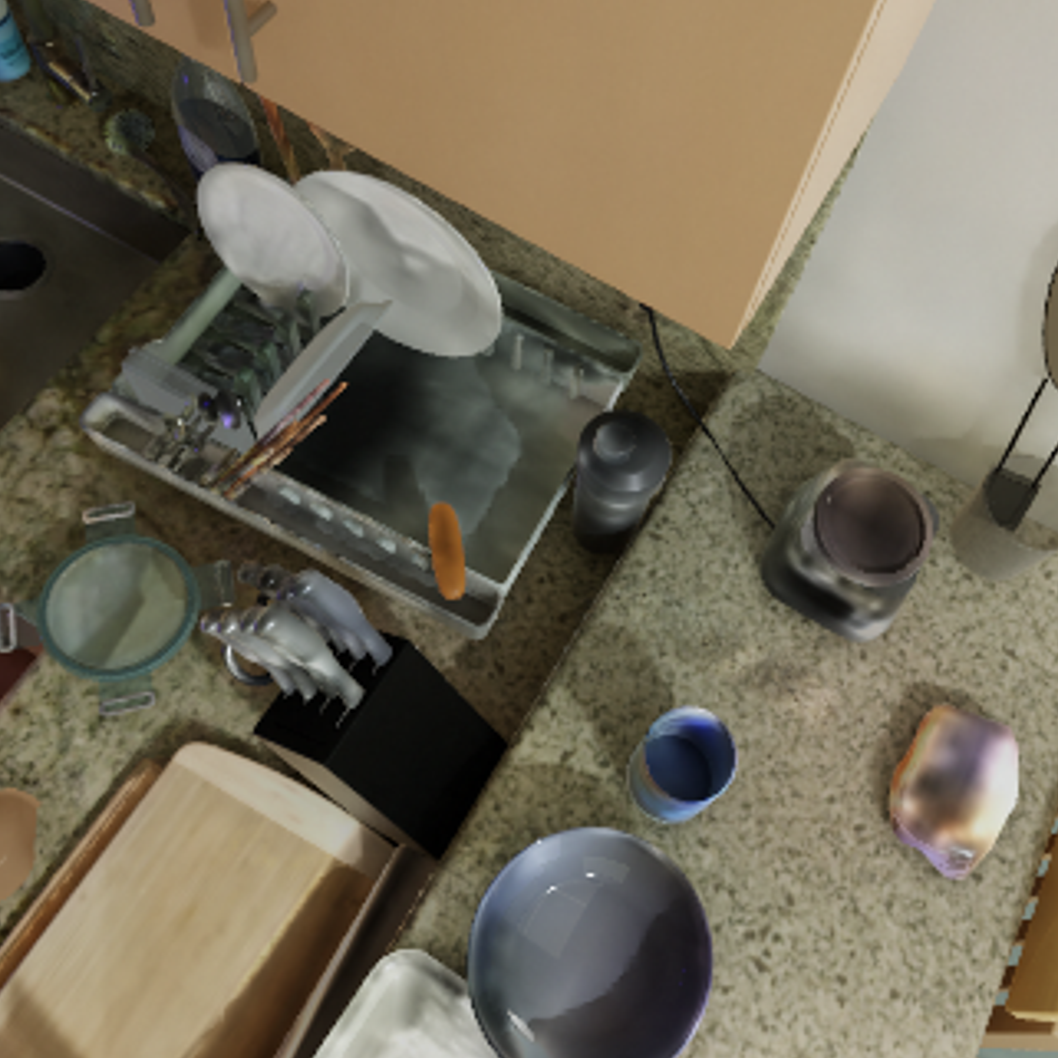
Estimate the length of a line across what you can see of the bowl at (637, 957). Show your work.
Actual size ≈ 20.8 cm
Opposite edges: (465, 964), (711, 964)
Size in pixels = 711 - 465 = 246 px
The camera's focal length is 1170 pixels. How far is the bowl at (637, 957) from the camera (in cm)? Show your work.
Depth = focal length * actual size / size in pixels = 1170 * 20.8 / 246 = 98.9 cm
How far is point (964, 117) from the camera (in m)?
0.947
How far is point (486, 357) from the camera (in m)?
1.409
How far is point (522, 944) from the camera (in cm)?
103.2
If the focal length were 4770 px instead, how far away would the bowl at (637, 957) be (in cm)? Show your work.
Depth = focal length * actual size / size in pixels = 4770 * 20.8 / 246 = 403.3 cm
